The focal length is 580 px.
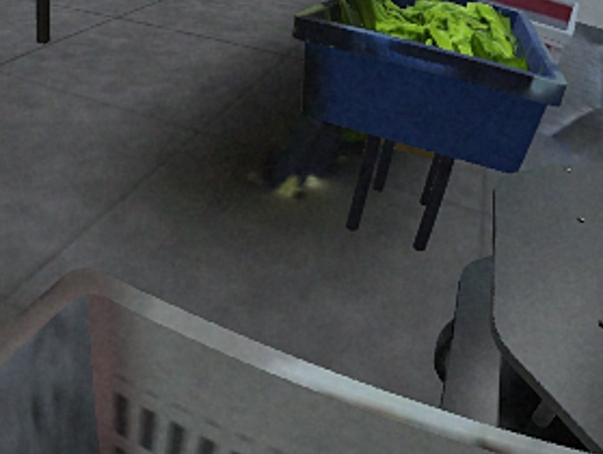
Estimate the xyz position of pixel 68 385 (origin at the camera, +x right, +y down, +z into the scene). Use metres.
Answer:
(-0.183, 0.136, 0.436)

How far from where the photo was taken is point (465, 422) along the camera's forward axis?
0.379 m

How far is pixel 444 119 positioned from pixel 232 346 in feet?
1.991

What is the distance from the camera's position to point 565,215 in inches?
26.47

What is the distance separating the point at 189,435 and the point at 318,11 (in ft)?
2.274

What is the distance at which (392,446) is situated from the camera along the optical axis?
0.386m

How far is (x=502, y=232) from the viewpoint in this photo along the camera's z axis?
620 mm

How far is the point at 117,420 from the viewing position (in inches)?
19.23

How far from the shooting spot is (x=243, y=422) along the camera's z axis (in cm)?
42.6

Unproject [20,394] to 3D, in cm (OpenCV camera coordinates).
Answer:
(-19.4, 12.8, 37.2)

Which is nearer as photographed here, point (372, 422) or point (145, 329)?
point (372, 422)

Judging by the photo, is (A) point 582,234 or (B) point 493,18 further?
(B) point 493,18

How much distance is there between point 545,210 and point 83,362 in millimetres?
540

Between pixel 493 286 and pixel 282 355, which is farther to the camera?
pixel 493 286

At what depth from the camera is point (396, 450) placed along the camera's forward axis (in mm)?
387

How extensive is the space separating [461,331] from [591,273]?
0.178 m

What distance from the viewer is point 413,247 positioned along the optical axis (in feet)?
4.190

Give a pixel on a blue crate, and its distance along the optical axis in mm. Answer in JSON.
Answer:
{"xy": [344, 72], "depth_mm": 892}
